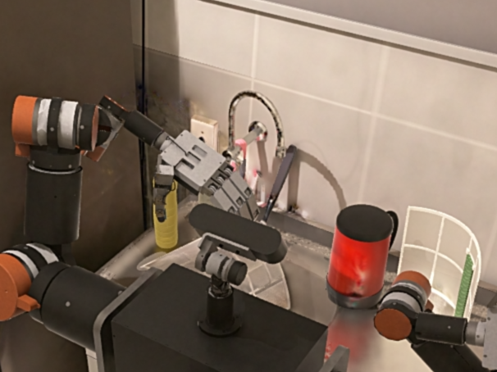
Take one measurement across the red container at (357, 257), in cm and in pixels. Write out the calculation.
Physical size ≈ 12.3 cm
Edge pixels: (331, 253), (386, 262)
Apparent size = √((386 − 331)² + (262 − 253)²) = 56 px
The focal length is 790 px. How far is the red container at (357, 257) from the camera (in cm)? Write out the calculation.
Distance = focal length × physical size ÷ apparent size = 790 × 12.3 ÷ 56 = 173.5 cm
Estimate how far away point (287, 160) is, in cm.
194.4
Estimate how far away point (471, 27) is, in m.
1.56
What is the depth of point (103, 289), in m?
1.41
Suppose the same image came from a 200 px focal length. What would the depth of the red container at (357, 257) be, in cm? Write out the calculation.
Distance = focal length × physical size ÷ apparent size = 200 × 12.3 ÷ 56 = 43.9 cm
